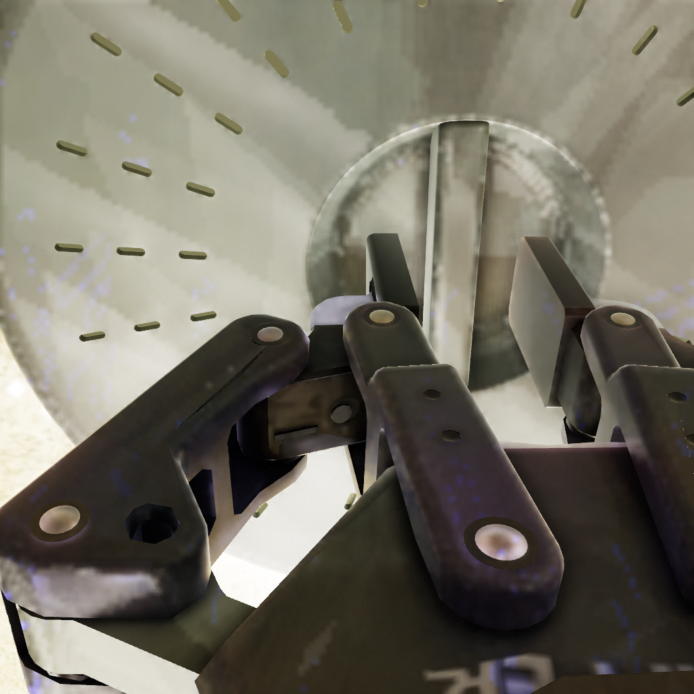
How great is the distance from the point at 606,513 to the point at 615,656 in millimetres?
21

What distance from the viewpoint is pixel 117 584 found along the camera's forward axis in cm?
8.0

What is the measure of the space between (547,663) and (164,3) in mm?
127

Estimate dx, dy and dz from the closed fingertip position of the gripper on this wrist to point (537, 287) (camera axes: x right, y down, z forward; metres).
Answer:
(0.014, 0.004, -0.019)

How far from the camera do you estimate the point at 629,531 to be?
88mm

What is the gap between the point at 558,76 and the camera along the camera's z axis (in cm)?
15.0

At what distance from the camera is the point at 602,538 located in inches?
3.42

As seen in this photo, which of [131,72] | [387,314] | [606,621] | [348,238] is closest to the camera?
[606,621]

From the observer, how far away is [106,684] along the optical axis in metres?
0.088

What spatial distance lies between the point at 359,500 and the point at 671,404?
0.042m

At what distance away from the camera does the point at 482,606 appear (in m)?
0.073

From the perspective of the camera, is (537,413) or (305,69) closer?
(305,69)

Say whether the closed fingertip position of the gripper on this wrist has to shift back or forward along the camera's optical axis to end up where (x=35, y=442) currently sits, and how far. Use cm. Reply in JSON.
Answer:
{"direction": "forward", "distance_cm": 11.9}

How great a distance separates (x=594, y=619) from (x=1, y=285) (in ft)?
0.470

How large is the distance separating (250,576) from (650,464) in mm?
267

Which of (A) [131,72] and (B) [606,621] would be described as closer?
(B) [606,621]

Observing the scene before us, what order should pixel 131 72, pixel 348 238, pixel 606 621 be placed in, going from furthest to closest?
1. pixel 348 238
2. pixel 131 72
3. pixel 606 621

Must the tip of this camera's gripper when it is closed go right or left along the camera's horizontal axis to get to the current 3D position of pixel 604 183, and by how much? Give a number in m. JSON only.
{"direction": "right", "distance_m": 0.030}

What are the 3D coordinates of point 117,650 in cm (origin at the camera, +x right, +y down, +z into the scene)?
(-2.4, 3.2, 8.2)

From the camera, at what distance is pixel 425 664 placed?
0.072m

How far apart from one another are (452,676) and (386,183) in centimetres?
12.5

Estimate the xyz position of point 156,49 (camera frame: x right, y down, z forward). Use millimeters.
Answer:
(-36, -56, 146)

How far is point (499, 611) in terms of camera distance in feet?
0.239

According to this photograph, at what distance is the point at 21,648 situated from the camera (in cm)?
9.1

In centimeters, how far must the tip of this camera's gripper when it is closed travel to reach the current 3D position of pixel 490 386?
3.2

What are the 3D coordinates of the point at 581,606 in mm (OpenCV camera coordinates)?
(24, 26, 78)

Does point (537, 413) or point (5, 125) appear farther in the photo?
point (537, 413)
